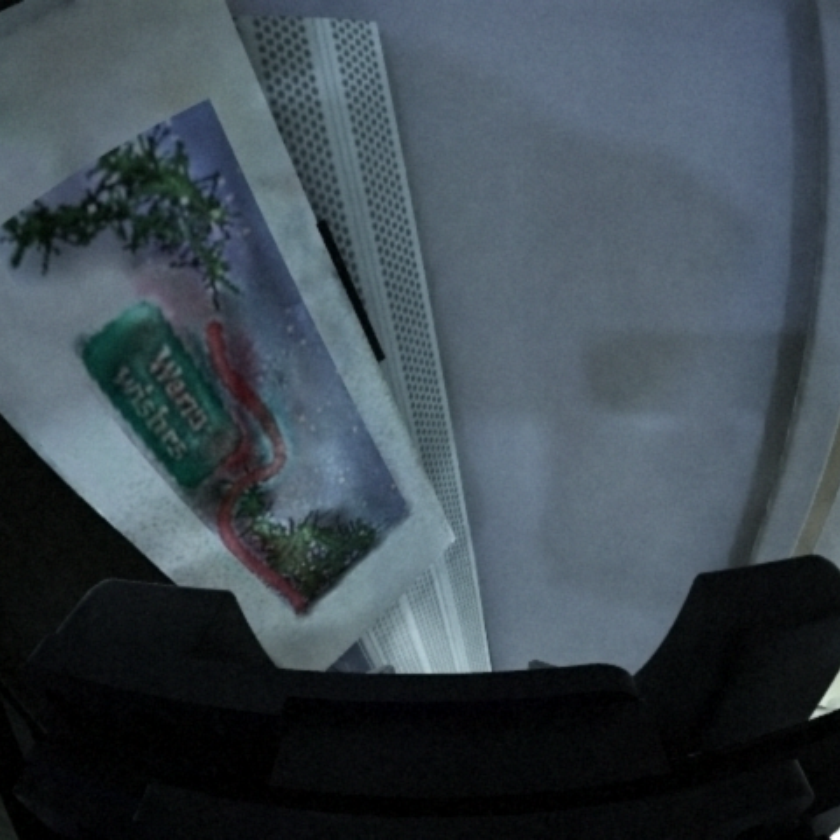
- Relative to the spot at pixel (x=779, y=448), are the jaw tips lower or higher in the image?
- lower
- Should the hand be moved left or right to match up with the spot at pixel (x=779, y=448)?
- right
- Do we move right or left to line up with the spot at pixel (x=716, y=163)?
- right
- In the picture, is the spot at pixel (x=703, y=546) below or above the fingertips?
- above
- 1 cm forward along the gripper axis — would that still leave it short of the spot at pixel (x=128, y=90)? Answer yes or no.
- yes
